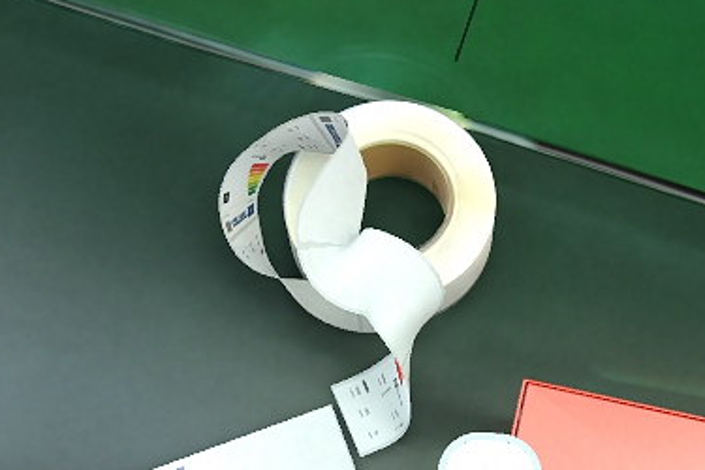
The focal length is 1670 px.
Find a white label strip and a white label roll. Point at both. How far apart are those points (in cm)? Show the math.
White label strip: pixel (282, 452), depth: about 108.5 cm
White label roll: pixel (382, 145), depth: about 109.4 cm
Difference across the image: about 21.1 cm
Depth difference = 109.4 - 108.5 = 0.9 cm
Distance = sqrt(difference across the image^2 + depth difference^2) = sqrt(21.1^2 + 0.9^2) = 21.1 cm
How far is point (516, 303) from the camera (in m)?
1.129
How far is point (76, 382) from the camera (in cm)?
109.6
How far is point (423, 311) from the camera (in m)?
1.030
